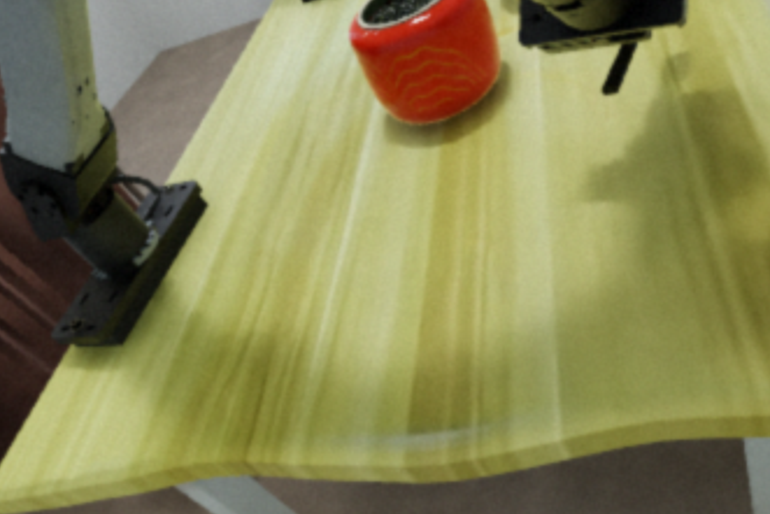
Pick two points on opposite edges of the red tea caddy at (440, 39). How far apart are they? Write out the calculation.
Actual size ≈ 12.4 cm
Edges: (363, 73), (493, 17)
Apparent size = √((493 - 363)² + (73 - 17)²) = 142 px
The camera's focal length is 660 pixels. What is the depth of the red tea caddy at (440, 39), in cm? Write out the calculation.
Distance from the camera = focal length · actual size / apparent size = 660 · 12.4 / 142 = 57.6 cm
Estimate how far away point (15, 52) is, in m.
0.447
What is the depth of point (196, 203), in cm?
68.2
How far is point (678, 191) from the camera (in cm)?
43.7
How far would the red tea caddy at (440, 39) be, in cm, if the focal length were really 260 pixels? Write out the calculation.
Distance from the camera = focal length · actual size / apparent size = 260 · 12.4 / 142 = 22.7 cm
